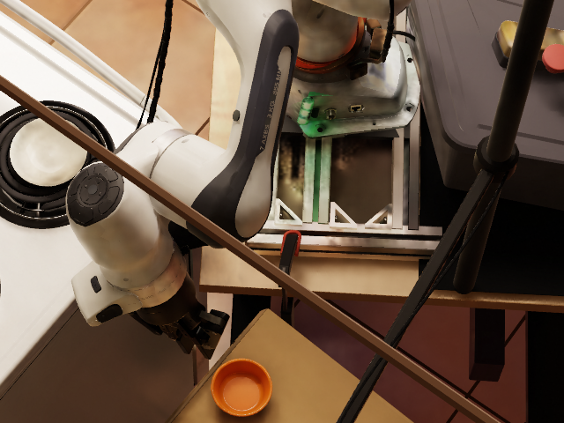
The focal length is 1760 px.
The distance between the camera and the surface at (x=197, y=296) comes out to 2.8 m.
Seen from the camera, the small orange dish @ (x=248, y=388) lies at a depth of 2.2 m.
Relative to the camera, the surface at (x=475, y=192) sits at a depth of 2.1 m.
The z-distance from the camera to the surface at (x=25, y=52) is 2.4 m.
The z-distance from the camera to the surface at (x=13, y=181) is 2.3 m.
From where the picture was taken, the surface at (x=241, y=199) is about 1.9 m away.
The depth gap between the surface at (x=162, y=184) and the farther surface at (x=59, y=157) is 0.5 m.
